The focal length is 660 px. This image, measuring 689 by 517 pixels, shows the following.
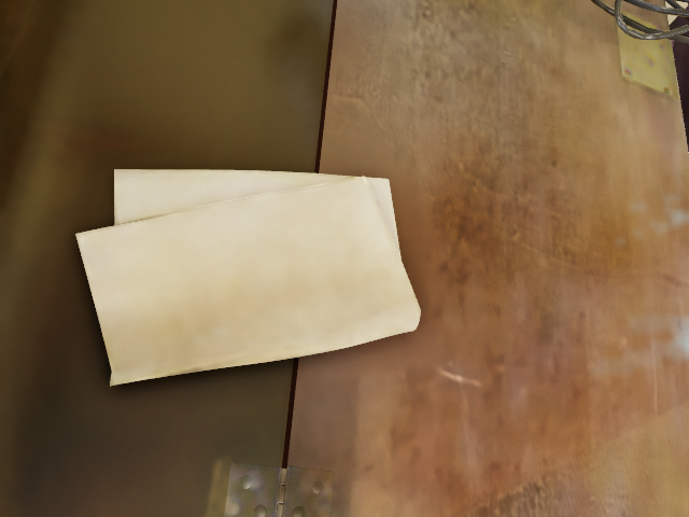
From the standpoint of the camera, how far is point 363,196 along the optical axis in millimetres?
404

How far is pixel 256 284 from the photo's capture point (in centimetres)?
36.7

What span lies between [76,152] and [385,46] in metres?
0.22

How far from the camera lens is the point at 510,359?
42.1cm

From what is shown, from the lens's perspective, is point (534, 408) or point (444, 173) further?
point (444, 173)

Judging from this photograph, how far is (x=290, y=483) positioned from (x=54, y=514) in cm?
11.1

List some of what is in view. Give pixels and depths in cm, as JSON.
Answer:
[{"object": "beige folded paper", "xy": [296, 243], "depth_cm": 37.9}]

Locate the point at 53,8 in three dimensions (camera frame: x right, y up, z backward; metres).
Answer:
(-0.177, 0.152, -0.404)

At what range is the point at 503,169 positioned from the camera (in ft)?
1.56

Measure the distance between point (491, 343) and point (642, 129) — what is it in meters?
0.26

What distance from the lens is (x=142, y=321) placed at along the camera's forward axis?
33.7 cm

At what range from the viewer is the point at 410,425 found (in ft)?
1.24

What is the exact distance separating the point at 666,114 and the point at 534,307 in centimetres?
25.8

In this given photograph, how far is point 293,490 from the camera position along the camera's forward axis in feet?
1.11

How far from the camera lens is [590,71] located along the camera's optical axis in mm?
556

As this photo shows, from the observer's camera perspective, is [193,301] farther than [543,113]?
No

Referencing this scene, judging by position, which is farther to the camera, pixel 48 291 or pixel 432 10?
pixel 432 10

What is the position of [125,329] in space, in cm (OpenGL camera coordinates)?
(-11.0, -3.5, -33.4)
